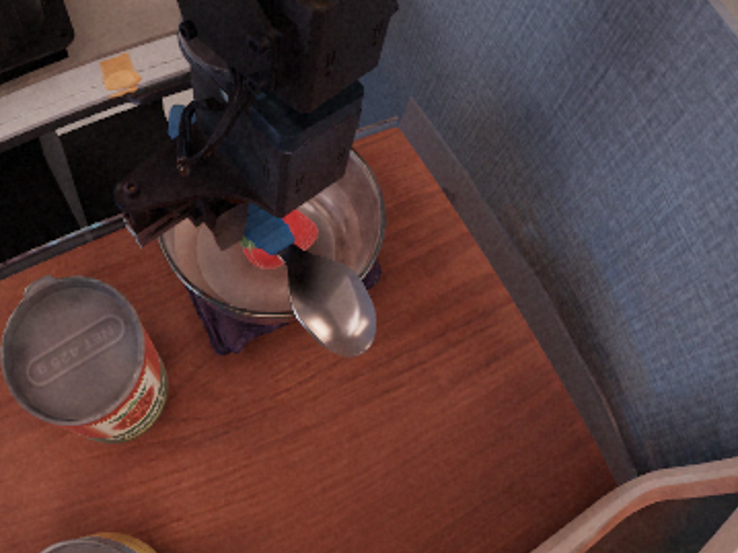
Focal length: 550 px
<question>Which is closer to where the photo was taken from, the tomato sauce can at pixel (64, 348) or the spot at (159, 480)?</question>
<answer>tomato sauce can at pixel (64, 348)</answer>
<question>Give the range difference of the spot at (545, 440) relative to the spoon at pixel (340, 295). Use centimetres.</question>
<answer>10.3</answer>
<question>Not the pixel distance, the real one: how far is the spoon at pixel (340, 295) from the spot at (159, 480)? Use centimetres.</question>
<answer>14.9</answer>
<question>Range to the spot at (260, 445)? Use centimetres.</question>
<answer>28.1</answer>
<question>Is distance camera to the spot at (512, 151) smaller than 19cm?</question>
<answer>No</answer>
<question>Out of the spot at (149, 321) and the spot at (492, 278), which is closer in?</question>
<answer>spot at (149, 321)</answer>
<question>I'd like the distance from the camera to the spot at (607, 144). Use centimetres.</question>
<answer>32.4</answer>
